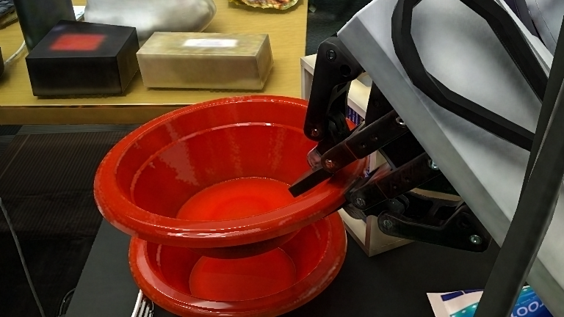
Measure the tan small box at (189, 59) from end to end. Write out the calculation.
Real size ≈ 18.1 cm
Opposite edges: (137, 59), (273, 61)
Size in pixels = √((273 - 137)² + (61 - 59)²) = 136 px
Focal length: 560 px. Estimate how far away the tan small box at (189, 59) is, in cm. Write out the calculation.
Distance = focal length · real size / size in pixels = 560 · 18.1 / 136 = 74.5 cm
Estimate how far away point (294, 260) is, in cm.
49.1
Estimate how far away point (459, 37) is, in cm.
15.5
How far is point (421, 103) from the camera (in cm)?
15.0
